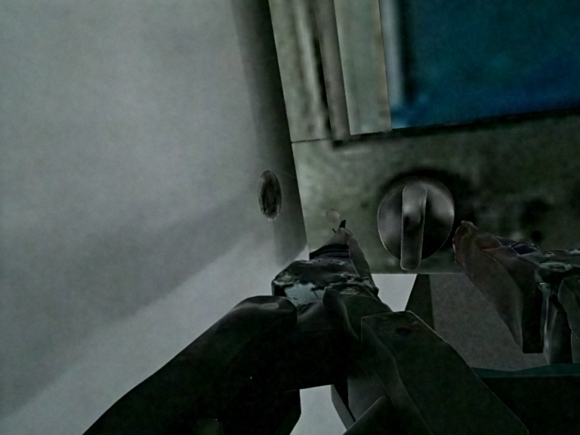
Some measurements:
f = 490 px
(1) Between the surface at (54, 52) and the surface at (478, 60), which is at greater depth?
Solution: The surface at (478, 60), it's more distant.
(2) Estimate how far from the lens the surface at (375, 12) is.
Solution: It's 192 millimeters away.
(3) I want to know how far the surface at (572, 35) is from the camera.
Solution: It's roughly 175 millimeters from the lens.
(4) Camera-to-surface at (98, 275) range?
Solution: It's 137 millimeters away.
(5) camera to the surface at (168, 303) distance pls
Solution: Looks like 164 millimeters.
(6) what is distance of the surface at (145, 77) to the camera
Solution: Somewhere near 157 millimeters.
